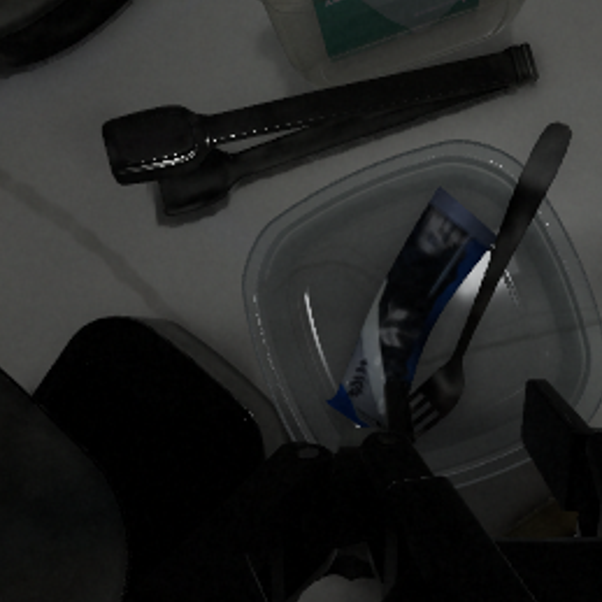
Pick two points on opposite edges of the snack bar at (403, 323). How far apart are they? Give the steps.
Actual size ≈ 13.3 cm
Edges: (349, 418), (467, 211)
Size in the image = √((467 - 349)² + (418 - 211)²) = 238 px
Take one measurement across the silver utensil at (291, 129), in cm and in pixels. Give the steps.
Actual size ≈ 23.8 cm
Edges: (113, 174), (536, 68)
Size in the image = √((536 - 113)² + (174 - 68)²) = 436 px
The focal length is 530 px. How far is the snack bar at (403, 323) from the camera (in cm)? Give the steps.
Distance = focal length · actual size / size in the image = 530 · 13.3 / 238 = 29.6 cm
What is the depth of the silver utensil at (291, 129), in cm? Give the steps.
Distance = focal length · actual size / size in the image = 530 · 23.8 / 436 = 28.9 cm
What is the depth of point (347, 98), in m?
0.287
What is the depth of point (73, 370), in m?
0.304
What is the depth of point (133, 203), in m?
0.353
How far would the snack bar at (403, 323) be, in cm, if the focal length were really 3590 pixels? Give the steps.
Distance = focal length · actual size / size in the image = 3590 · 13.3 / 238 = 200.6 cm
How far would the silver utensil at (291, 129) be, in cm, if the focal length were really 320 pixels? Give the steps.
Distance = focal length · actual size / size in the image = 320 · 23.8 / 436 = 17.5 cm
